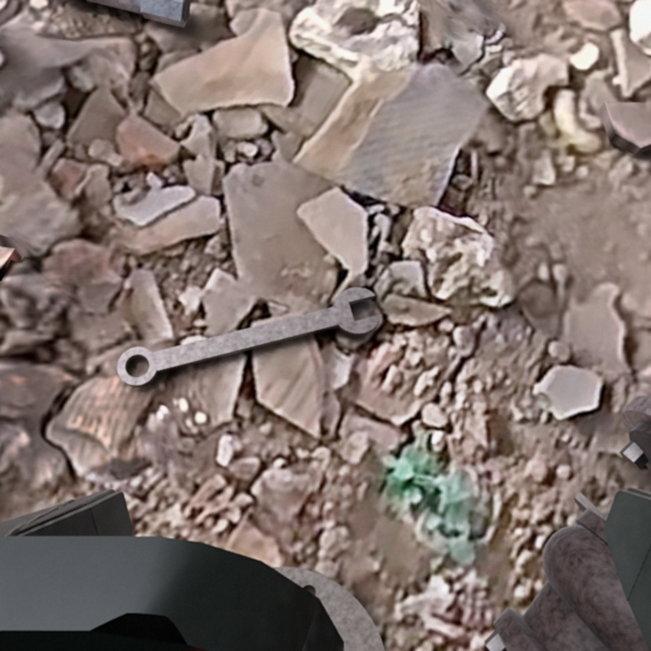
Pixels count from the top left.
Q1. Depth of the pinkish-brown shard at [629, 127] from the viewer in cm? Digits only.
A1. 39.8

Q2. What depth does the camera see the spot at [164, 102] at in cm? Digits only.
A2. 39.8

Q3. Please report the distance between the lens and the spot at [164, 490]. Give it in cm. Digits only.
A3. 33.4

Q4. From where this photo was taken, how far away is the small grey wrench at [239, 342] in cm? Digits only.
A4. 34.7

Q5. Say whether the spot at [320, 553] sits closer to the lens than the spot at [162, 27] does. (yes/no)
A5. yes

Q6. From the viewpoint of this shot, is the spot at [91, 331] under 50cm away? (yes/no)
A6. yes

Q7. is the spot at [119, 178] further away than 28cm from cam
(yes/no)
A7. yes

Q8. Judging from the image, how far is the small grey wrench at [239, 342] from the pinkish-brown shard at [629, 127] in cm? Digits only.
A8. 23.4

